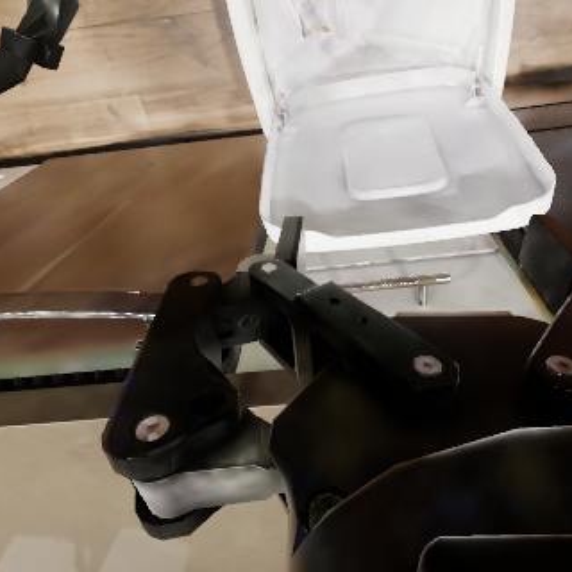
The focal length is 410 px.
**does the gripper's pointing line pass within 2 centimetres of the white bin at [367, 136]
(Y/N)**
N

**Could you tell me how far to the left or right the point at [102, 378] is from the fingers?**
25.9 centimetres left, roughly.

**Is the point at [340, 113] positioned to the left or right of the gripper in this frame?**
Left, I think.

**Euclidean distance, fingertips → the point at [386, 120]?**
37.7 centimetres in a straight line.

